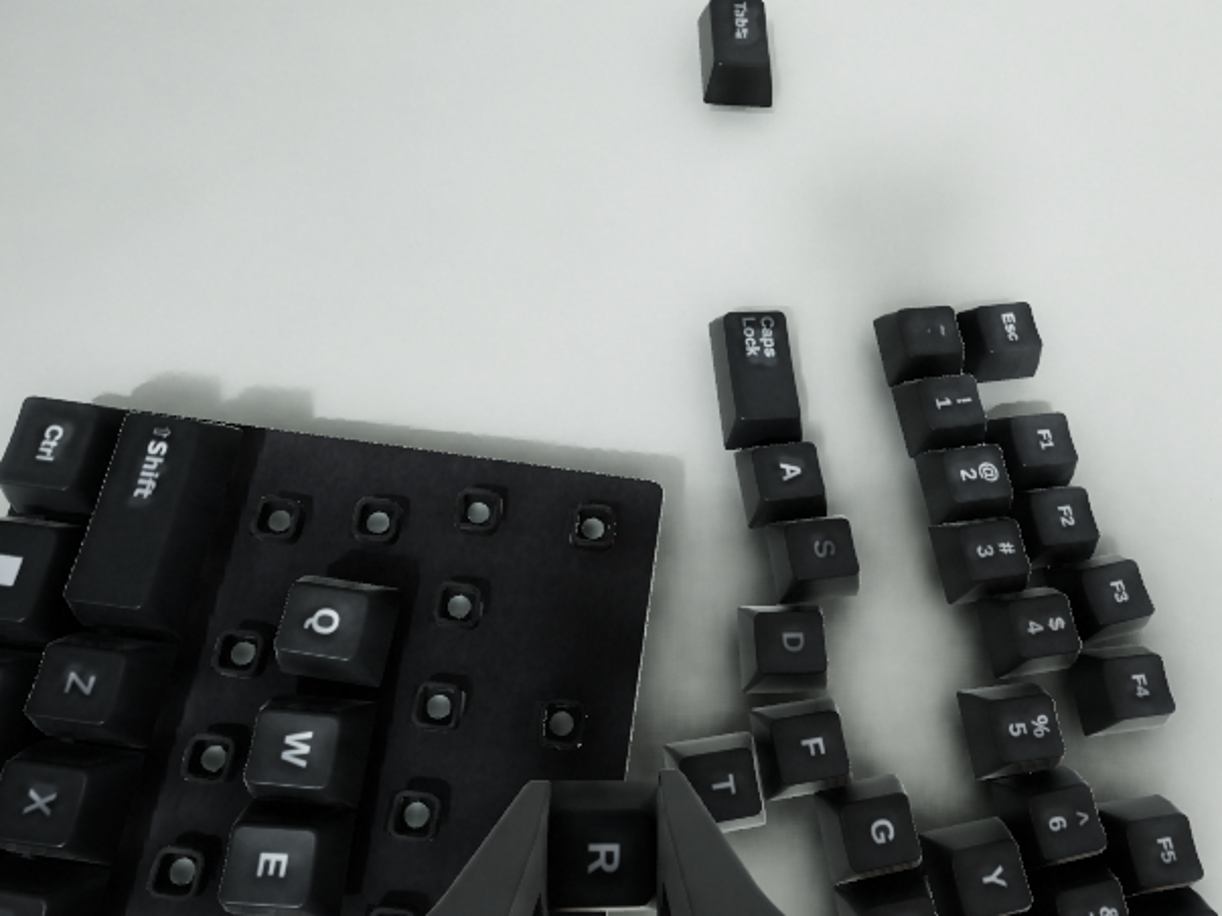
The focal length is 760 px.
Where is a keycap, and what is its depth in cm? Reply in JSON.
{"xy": [1064, 817], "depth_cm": 15.0}
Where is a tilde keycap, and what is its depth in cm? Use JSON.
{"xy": [933, 335], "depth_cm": 17.5}
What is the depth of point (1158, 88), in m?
0.221
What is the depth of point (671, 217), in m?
0.192
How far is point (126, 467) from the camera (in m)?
0.137
